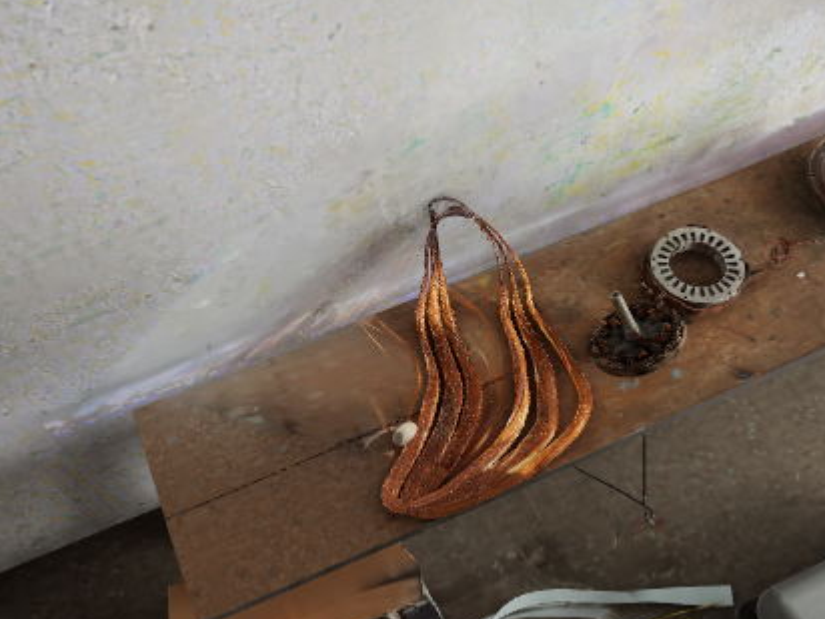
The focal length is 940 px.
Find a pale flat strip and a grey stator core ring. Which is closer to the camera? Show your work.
Pale flat strip: at (711, 593), depth ≈ 166.3 cm
Grey stator core ring: at (659, 287), depth ≈ 143.5 cm
Comparison: 143.5 < 166.3
Closer: grey stator core ring
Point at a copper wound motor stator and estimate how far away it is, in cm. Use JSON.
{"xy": [627, 333], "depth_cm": 135.5}
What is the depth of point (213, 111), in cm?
113.6
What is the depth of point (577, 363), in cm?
140.2
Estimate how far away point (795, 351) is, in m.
1.368
